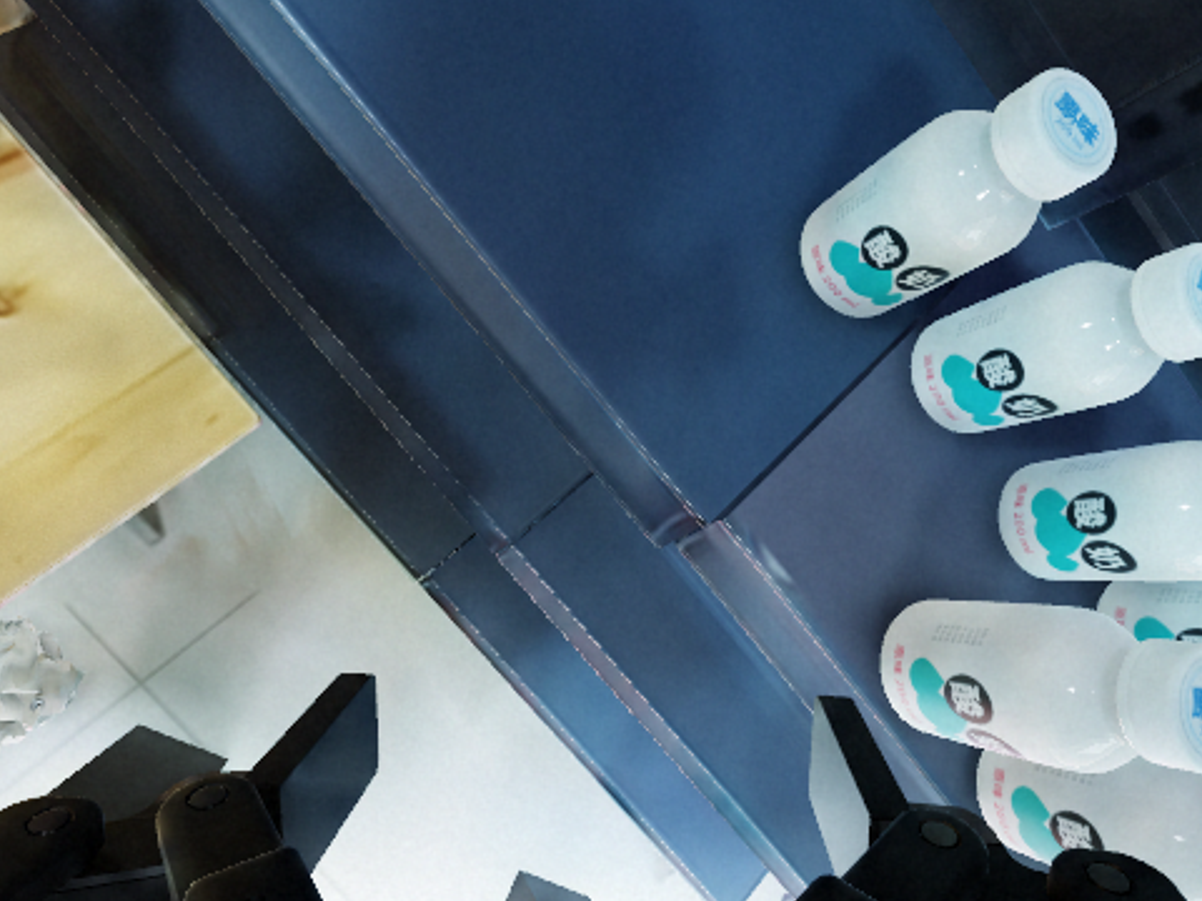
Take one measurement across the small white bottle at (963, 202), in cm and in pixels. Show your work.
True size ≈ 5.6 cm
Edge pixels: (916, 131), (999, 255)
Apparent size = √((999 - 916)² + (255 - 131)²) = 149 px
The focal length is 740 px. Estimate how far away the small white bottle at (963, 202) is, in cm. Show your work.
Depth = focal length × true size / apparent size = 740 × 5.6 / 149 = 27.8 cm
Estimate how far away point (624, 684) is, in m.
0.74
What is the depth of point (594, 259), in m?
0.32
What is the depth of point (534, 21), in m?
0.32
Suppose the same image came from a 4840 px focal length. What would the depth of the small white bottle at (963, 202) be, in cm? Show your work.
Depth = focal length × true size / apparent size = 4840 × 5.6 / 149 = 181.9 cm
